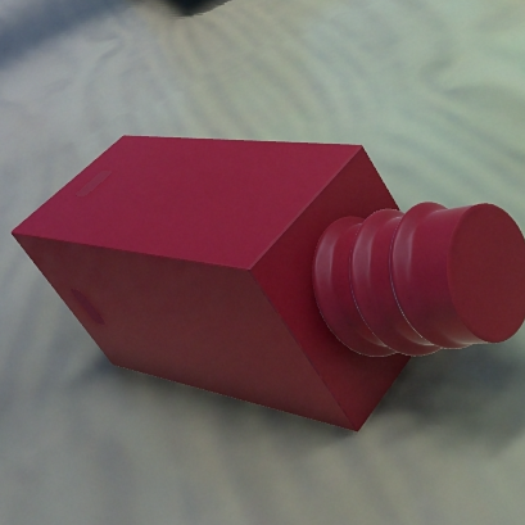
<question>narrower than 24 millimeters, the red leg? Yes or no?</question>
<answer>no</answer>
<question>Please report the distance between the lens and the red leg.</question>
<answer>155 millimeters</answer>
